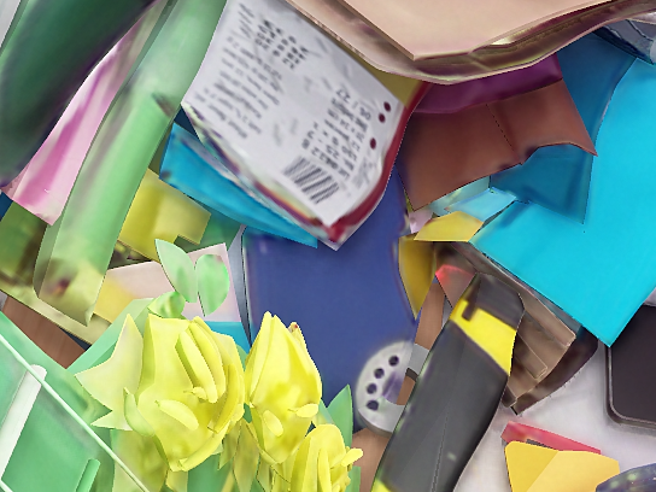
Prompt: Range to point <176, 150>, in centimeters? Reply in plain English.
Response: Point <176, 150> sits about 50.8 centimeters away.

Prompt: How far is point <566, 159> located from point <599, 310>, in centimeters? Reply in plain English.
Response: I get 8.9 centimeters.

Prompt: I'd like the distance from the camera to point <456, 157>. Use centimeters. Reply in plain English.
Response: The depth is 57.2 centimeters.

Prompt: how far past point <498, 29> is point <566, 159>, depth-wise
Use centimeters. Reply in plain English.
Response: Around 8.5 centimeters deeper.

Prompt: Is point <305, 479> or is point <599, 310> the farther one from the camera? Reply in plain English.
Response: Point <599, 310> is further away.

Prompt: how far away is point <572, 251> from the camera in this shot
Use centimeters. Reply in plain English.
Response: Close to 55.2 centimeters.

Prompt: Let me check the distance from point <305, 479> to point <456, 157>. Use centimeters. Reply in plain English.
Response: 22.2 centimeters

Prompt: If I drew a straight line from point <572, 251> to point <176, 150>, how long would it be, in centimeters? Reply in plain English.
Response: roughly 21.6 centimeters

